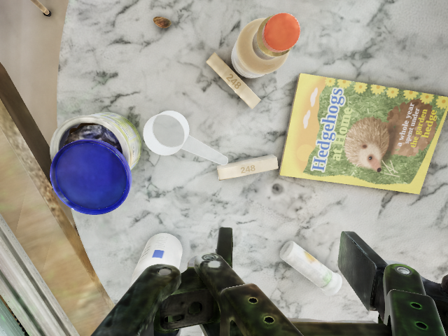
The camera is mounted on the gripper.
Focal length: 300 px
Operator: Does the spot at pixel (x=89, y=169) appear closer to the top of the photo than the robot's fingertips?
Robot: Yep
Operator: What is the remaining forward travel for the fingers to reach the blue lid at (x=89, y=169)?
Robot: Around 16.5 cm
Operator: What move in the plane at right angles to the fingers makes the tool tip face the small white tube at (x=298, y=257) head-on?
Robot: 6.5 cm to the right and 12.4 cm down
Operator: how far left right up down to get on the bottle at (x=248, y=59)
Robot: 1.2 cm to the left and 11.4 cm up
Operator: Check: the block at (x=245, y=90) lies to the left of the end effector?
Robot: Yep
